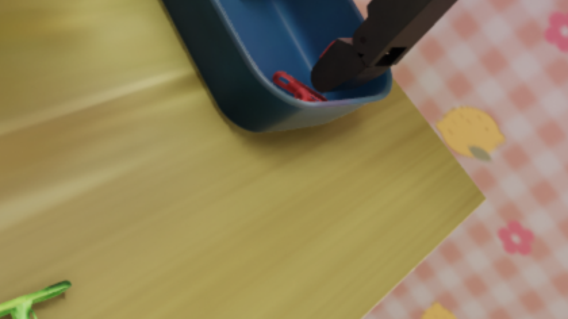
Input: Can you tell me whether the point at (x=233, y=10) or the point at (x=258, y=99) is closer to the camera?
a. the point at (x=258, y=99)
b. the point at (x=233, y=10)
Output: a.
Input: Could you check if the red clothespin at (x=296, y=85) is closer to the camera than 300 millimetres?
a. Yes
b. No
Output: b.
Input: Would you say the point at (x=168, y=8) sits under 400 millimetres away from the camera?
a. Yes
b. No
Output: b.
Input: Given the point at (x=277, y=80) and the point at (x=280, y=92), return the one farther from the camera.
a. the point at (x=277, y=80)
b. the point at (x=280, y=92)
Output: a.
Input: Guess how far the point at (x=253, y=25) is from the lens.
a. 79 millimetres
b. 343 millimetres
c. 165 millimetres
d. 713 millimetres
Output: d.
Input: How far from the camera would you say the point at (x=162, y=2) is?
a. 396 millimetres
b. 649 millimetres
Output: b.
